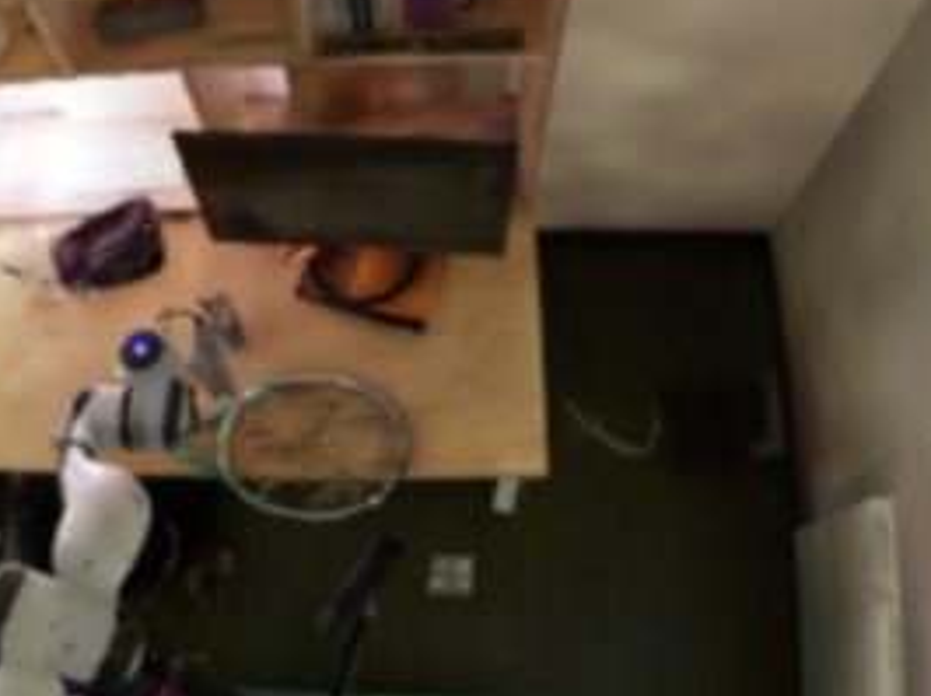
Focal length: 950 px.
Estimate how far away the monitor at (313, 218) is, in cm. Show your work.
Real size ~ 53.2 cm
Edges: (203, 215), (507, 225)
Size in the image = sqrt((507 - 203)**2 + (225 - 215)**2) = 304 px
Depth = focal length * real size / size in the image = 950 * 53.2 / 304 = 166.2 cm
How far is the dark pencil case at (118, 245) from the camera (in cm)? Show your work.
Real size ~ 23.4 cm
Edges: (56, 270), (160, 229)
Size in the image = sqrt((160 - 56)**2 + (270 - 229)**2) = 112 px
Depth = focal length * real size / size in the image = 950 * 23.4 / 112 = 198.5 cm
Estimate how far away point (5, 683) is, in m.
1.05
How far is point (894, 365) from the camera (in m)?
1.79
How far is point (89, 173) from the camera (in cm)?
197.2
